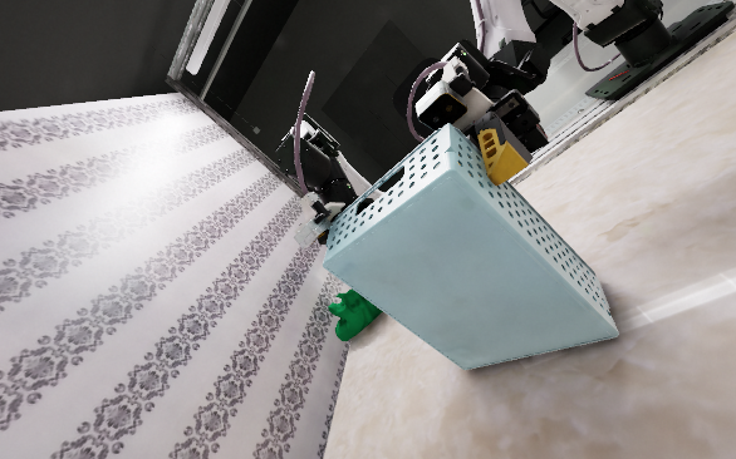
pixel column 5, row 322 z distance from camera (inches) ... 15
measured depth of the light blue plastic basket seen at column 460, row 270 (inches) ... 12
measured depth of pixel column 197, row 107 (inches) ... 40
